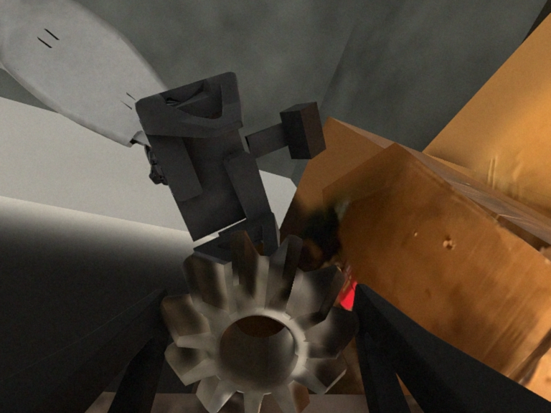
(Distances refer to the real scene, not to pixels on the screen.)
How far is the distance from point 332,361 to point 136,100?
286 mm

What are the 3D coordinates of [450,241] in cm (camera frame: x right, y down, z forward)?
(27.4, 5.4, 51.5)

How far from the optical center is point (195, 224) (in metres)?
0.265

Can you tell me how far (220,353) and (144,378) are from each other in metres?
0.022

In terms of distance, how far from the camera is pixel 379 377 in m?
0.088

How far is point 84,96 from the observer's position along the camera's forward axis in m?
0.286

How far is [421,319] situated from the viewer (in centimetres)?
53.4

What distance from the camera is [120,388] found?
0.292ft

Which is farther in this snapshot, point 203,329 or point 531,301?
point 531,301

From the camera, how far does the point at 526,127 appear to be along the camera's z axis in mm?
562

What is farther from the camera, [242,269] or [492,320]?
[492,320]

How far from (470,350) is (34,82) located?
58.2 centimetres

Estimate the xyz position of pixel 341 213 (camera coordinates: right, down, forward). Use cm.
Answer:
(16.3, 1.7, 81.8)

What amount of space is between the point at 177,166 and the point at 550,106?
59.6 cm

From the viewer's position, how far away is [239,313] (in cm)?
8.6

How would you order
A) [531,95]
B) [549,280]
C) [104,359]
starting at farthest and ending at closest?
[531,95] > [549,280] > [104,359]

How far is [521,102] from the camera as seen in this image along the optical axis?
22.43 inches
